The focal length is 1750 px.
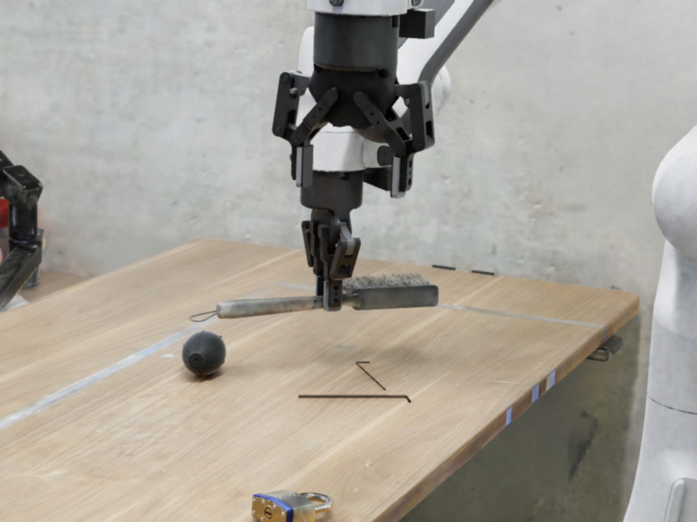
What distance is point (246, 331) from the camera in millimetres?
2317

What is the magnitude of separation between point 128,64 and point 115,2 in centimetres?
10.4

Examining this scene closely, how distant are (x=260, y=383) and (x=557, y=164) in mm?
741

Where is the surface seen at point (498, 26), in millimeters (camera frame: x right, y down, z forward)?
(224, -351, 2623)

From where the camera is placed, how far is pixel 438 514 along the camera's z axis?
281.9cm

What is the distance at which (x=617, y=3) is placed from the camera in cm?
254.4

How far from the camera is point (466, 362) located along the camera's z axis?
221.0cm

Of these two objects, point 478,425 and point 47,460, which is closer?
point 47,460

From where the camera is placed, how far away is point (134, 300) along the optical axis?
245.8 centimetres

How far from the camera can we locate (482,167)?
267.6 centimetres

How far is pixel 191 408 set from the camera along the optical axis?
198.6 centimetres

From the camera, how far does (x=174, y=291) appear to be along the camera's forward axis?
251.2 centimetres

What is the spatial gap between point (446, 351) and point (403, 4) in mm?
810

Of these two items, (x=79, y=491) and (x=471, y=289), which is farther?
(x=471, y=289)

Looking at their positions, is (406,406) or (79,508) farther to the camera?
(406,406)

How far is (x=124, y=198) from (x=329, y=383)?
37.39 inches

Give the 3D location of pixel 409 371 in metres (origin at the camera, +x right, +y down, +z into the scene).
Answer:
(0.075, 0.136, 2.162)
